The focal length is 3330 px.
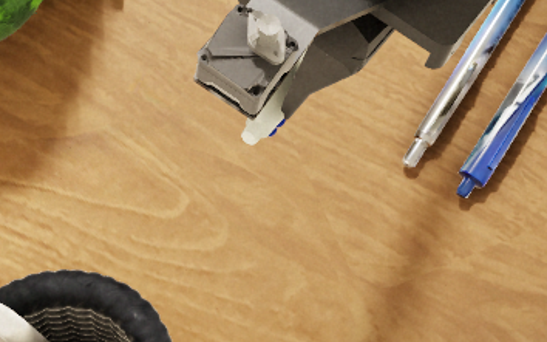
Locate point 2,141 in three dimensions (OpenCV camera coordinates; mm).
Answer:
(-113, -12, 1386)

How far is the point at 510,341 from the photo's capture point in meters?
1.363

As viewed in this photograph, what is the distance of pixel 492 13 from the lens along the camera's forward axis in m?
1.398

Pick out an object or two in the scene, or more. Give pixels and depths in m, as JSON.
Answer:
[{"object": "blue silver pen", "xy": [501, 8], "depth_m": 1.397}]

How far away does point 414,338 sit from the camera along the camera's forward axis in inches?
53.66

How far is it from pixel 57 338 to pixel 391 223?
0.151 m

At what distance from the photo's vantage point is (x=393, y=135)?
4.557 feet

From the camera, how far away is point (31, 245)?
1.373m

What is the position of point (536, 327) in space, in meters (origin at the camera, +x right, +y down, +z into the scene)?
(0.108, 0.064, 1.365)

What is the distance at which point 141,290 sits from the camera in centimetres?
136.8

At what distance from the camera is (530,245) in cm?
137.5

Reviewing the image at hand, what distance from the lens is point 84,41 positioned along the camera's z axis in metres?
1.400

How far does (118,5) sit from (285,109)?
0.193 m
